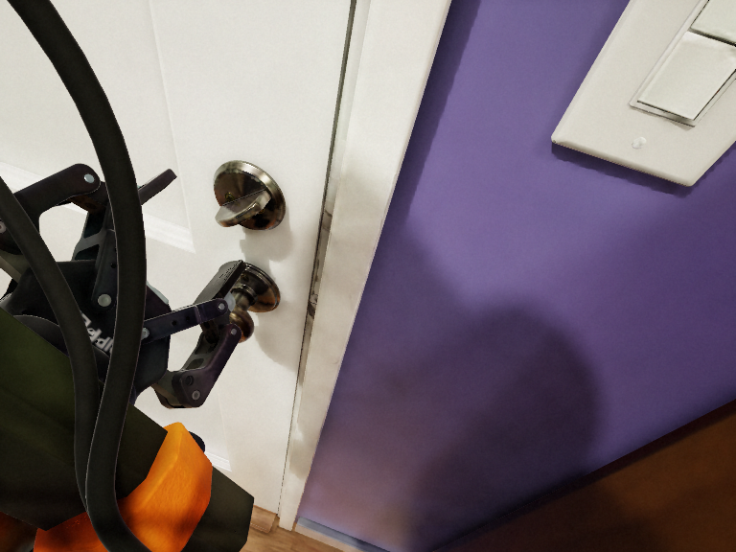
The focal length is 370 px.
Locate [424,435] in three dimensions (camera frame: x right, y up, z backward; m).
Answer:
(0.074, -0.209, -0.491)

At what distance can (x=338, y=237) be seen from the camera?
0.280 metres

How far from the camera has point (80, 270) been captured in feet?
0.601

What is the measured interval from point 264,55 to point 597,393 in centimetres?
38.6

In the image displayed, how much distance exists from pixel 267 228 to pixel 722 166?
0.296 meters

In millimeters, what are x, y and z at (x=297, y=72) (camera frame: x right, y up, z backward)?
(-43, 124, -229)

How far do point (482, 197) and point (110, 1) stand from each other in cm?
27.8

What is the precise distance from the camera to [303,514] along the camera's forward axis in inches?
36.68

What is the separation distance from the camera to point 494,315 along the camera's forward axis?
1.041 ft

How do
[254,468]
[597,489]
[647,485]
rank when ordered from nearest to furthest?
1. [647,485]
2. [597,489]
3. [254,468]

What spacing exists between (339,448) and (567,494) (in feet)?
1.051

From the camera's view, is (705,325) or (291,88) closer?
(291,88)

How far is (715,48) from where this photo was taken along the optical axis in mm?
161

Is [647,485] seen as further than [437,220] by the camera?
Yes

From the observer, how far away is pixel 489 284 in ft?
0.973

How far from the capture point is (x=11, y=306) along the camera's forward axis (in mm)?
158

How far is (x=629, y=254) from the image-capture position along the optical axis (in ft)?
0.814
